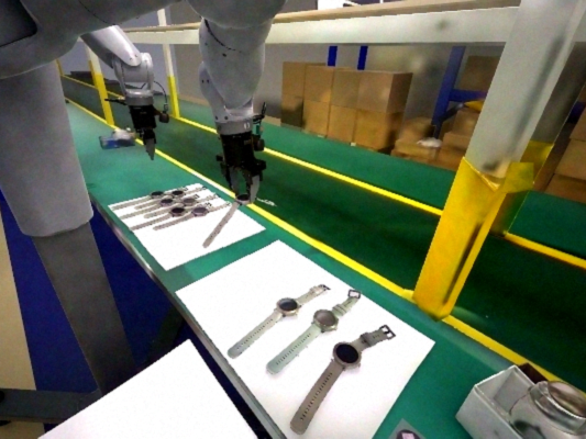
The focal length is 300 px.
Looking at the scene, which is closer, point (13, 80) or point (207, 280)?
point (13, 80)

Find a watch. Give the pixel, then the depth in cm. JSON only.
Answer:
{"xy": [240, 199], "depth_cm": 67.3}

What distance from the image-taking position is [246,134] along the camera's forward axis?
23.20 inches

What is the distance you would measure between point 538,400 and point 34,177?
0.772m

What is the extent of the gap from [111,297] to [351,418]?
23.40 inches

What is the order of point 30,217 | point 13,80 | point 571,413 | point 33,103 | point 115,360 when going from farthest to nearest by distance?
point 115,360 > point 30,217 > point 33,103 > point 13,80 > point 571,413

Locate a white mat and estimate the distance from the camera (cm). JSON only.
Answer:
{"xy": [286, 272], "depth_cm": 68.9}

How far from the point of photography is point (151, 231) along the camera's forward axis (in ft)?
2.627

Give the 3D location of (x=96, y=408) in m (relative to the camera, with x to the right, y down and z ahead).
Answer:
(-0.318, 0.305, 0.455)

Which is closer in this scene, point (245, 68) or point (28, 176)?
point (245, 68)

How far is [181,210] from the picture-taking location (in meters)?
0.888

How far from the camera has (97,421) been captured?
439 millimetres

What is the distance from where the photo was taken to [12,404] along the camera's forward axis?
93.6 centimetres

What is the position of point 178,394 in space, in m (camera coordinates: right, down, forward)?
(-0.194, 0.296, 0.488)

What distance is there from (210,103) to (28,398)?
1199mm

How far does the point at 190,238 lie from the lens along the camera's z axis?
0.782 metres

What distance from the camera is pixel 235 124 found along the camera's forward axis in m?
0.563

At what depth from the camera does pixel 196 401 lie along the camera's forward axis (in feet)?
1.579

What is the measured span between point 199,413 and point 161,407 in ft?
0.211
